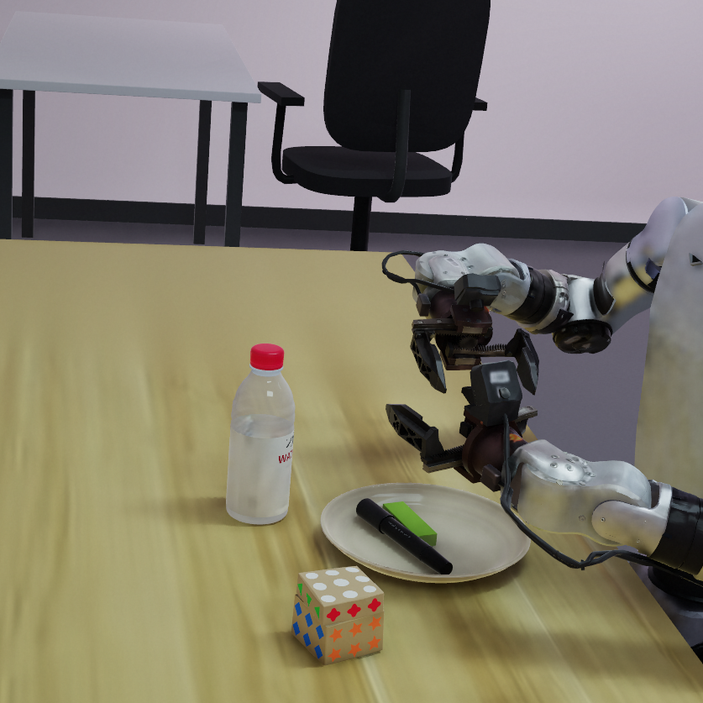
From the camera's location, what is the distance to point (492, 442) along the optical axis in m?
1.232

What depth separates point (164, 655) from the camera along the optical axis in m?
1.163

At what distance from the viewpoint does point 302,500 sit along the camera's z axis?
1.456 m

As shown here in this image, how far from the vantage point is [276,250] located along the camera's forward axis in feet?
7.623

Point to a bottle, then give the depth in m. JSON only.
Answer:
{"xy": [269, 501], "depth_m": 1.386}

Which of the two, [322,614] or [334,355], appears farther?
[334,355]

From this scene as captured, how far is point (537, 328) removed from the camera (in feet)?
5.105

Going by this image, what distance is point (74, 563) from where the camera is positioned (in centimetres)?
129.4

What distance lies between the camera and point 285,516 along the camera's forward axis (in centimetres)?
141.9

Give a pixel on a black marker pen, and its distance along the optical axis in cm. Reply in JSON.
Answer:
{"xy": [401, 534], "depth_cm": 135.4}

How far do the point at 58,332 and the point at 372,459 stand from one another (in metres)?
0.517

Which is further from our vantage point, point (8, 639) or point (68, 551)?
point (68, 551)

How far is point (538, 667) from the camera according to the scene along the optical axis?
1191 mm

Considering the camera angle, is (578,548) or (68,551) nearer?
(68,551)

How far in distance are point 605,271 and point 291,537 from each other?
43.6 centimetres

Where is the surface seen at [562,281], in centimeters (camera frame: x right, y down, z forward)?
(22.2, -7.3, 154.9)

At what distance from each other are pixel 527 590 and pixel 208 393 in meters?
0.538

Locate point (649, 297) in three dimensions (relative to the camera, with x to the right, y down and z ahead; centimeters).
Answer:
(30.4, -5.5, 149.7)

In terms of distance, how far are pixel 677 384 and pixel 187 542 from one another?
46.6 centimetres

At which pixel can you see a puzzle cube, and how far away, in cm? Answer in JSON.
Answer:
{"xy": [322, 626], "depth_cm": 116.1}
